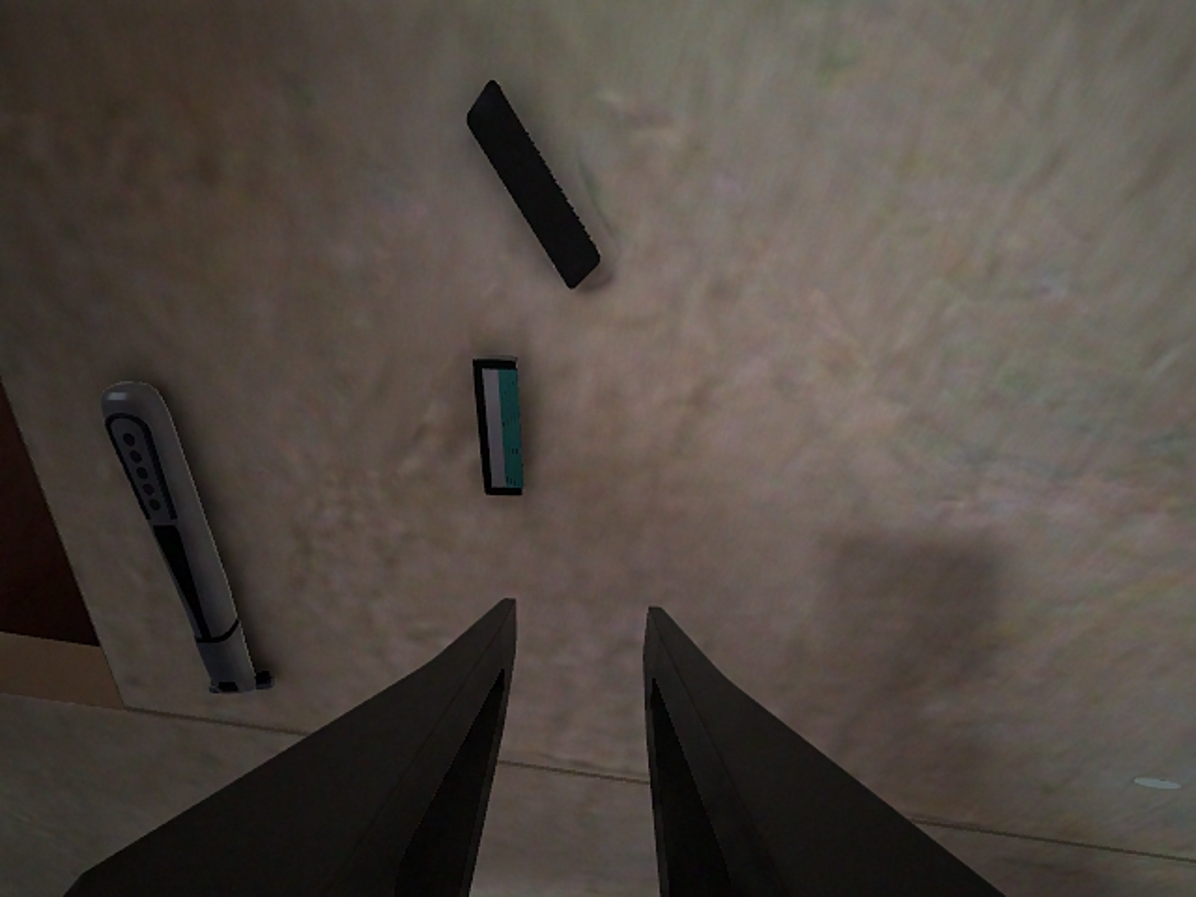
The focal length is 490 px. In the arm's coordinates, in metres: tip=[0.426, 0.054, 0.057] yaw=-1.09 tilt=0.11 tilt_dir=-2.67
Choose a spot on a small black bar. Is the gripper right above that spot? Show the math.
Small black bar: pixel (520, 150)
Spot straight below the gripper: (587, 516)
Offset right in the image ≈ -0.018 m
Offset up in the image ≈ 0.094 m
Image right, in the arm's axes = (cos(yaw), sin(yaw)) = (cos(-1.09), sin(-1.09)) = (0.462, -0.887)
Image up, in the arm's axes = (-sin(yaw), cos(yaw)) = (0.887, 0.462)
Move = offset right * image right + offset up * image up = -0.018 * (0.462, -0.887) + 0.094 * (0.887, 0.462) = (0.075, 0.059) m
Goal = tip + move = (0.426, 0.054) + (0.075, 0.059) = (0.501, 0.113) m
Distance to move = sqrt(0.075^2 + 0.059^2) = 0.095 m
Lined up (within 0.02 m)? 0.095 >= 0.02, so no
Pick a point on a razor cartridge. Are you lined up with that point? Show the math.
Razor cartridge: pixel (494, 419)
Spot straight below the gripper: (587, 516)
Offset right in the image ≈ -0.026 m
Offset up in the image ≈ 0.033 m
Image right, in the arm's axes = (cos(yaw), sin(yaw)) = (cos(-1.09), sin(-1.09)) = (0.462, -0.887)
Image up, in the arm's axes = (-sin(yaw), cos(yaw)) = (0.887, 0.462)
Move = offset right * image right + offset up * image up = -0.026 * (0.462, -0.887) + 0.033 * (0.887, 0.462) = (0.017, 0.038) m
Goal = tip + move = (0.426, 0.054) + (0.017, 0.038) = (0.443, 0.092) m
Distance to move = sqrt(0.017^2 + 0.038^2) = 0.042 m
Lined up (within 0.02 m)? 0.042 >= 0.02, so no
